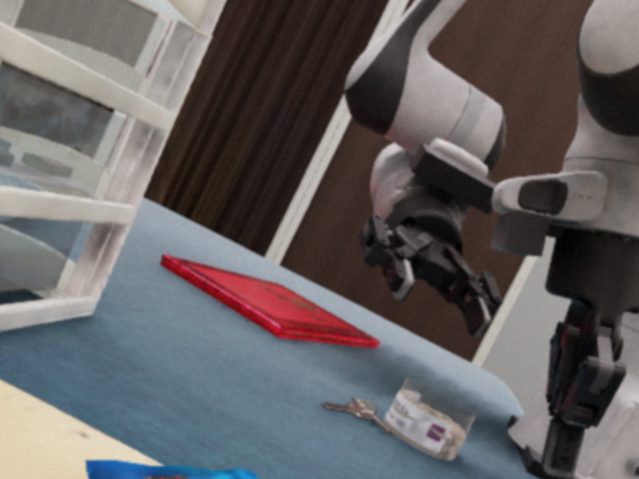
(1) Give me the depth of the certificate folder at pixel (x=258, y=305).
Solution: 675 mm
(2) Give me the depth of the round clear container at pixel (x=439, y=409).
Solution: 492 mm
(3) Give me the depth of the silver keychain at pixel (x=361, y=413).
Solution: 506 mm
(4) Give me the depth of the surface at (x=111, y=236).
Solution: 448 mm
(5) Give me the depth of the surface at (x=505, y=92).
Solution: 1587 mm
(6) Give me the depth of the surface at (x=554, y=429).
Solution: 496 mm
(7) how far away is the surface at (x=351, y=222) from the camera in this shot
Solution: 1600 mm
